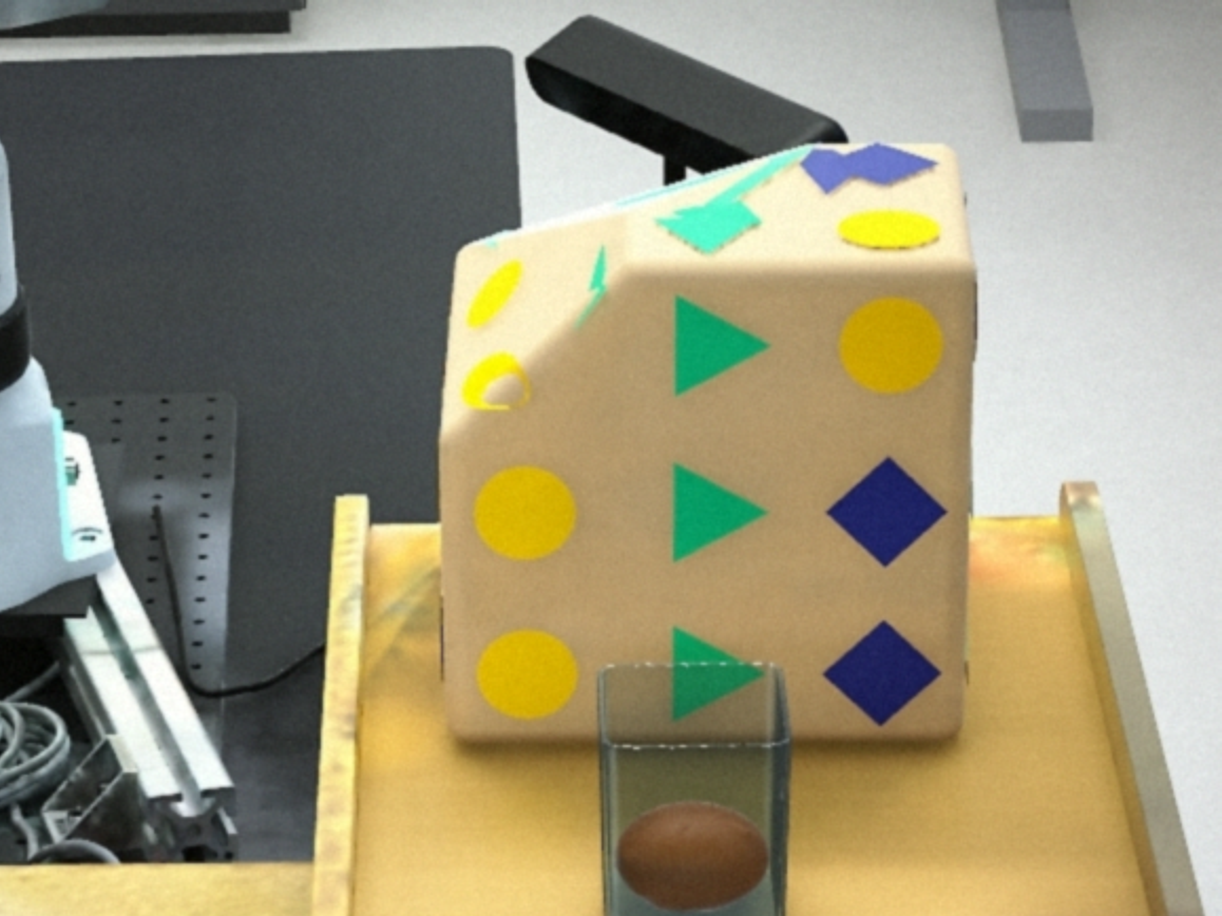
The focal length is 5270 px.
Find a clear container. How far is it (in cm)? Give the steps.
Position in the image: (680, 885)
Endpoints: (601, 809), (789, 809)
Span in pixels = 789 - 601 = 188 px
Actual span ≈ 5.9 cm
Distance = focal length · actual span / span in pixels = 5270 · 5.9 / 188 = 165.4 cm
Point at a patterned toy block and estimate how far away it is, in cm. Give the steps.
Position in the image: (798, 516)
Endpoints: (436, 442), (970, 442)
Span in pixels = 970 - 436 = 534 px
Actual span ≈ 17.8 cm
Distance = focal length · actual span / span in pixels = 5270 · 17.8 / 534 = 175.7 cm
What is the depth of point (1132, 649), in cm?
183.2
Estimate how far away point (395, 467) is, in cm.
278.6
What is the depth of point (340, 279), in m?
3.028
